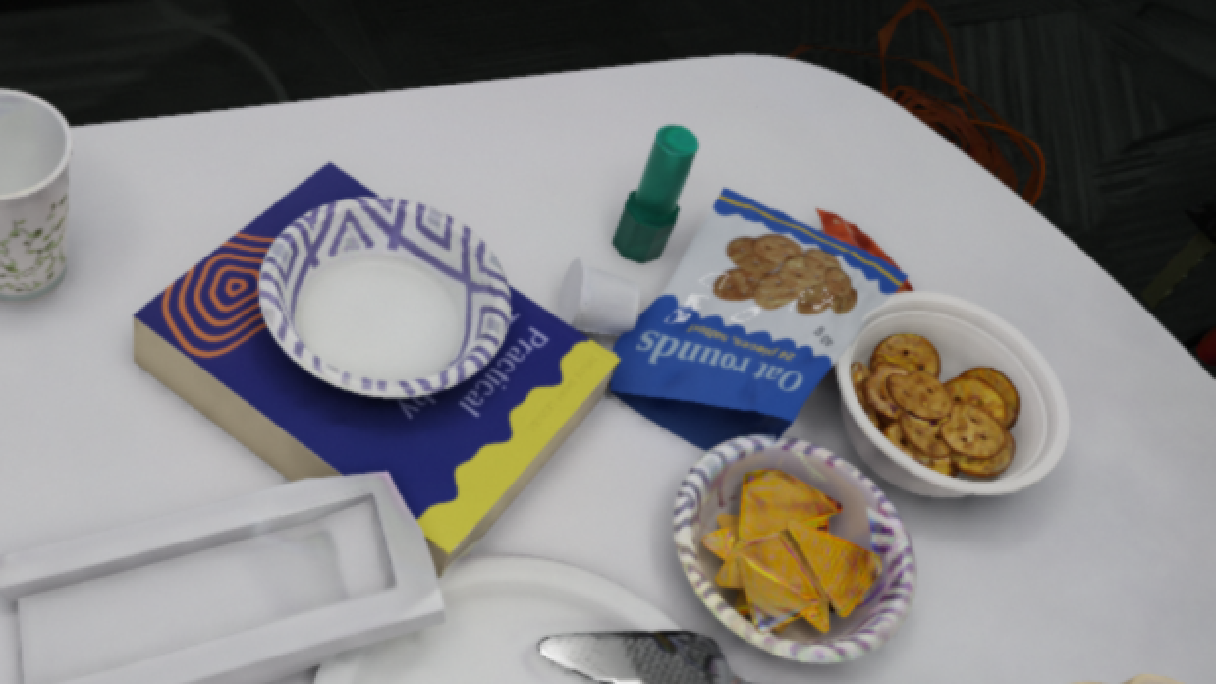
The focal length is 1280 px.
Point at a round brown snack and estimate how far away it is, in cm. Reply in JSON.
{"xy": [906, 342], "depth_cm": 87.3}
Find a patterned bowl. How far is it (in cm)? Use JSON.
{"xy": [415, 329], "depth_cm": 80.0}
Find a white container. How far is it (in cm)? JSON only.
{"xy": [222, 578], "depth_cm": 71.1}
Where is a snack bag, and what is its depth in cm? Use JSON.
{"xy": [733, 352], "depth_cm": 83.0}
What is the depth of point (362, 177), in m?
0.925
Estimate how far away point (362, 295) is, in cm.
80.8
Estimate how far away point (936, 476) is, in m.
0.781
